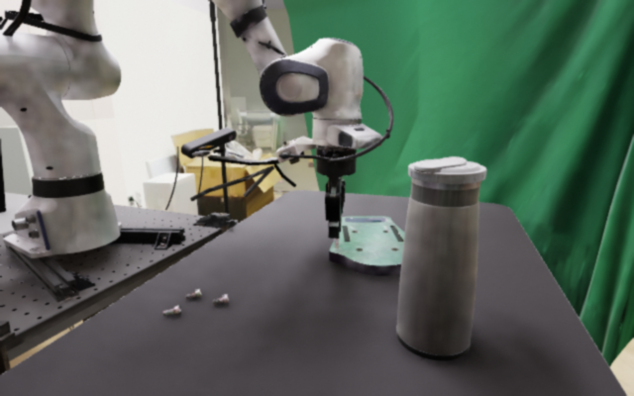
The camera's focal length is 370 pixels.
- the gray thermos jug at pixel (445, 224) width across: 8.7 centimetres
